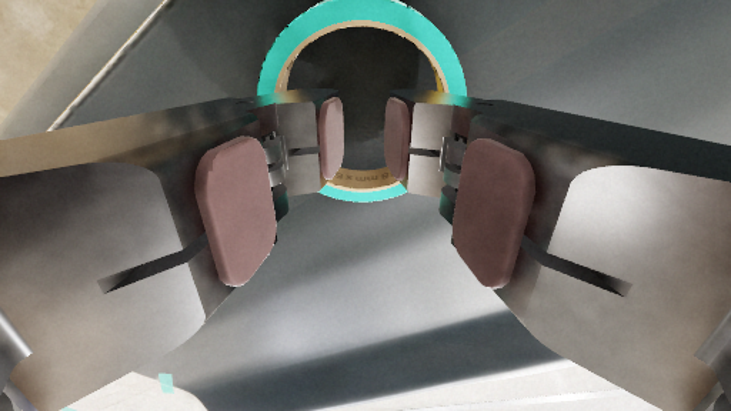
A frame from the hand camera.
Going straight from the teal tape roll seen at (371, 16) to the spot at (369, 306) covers 24.9 cm.
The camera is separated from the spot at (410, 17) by 11.0 cm.
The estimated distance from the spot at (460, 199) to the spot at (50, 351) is 7.6 cm.
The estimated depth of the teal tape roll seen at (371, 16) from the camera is 10.9 cm.
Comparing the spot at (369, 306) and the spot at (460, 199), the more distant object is the spot at (369, 306).
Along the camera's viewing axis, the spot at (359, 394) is 37.3 cm out.
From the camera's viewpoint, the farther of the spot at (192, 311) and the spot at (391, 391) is the spot at (391, 391).
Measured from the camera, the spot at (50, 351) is 4.1 cm away.
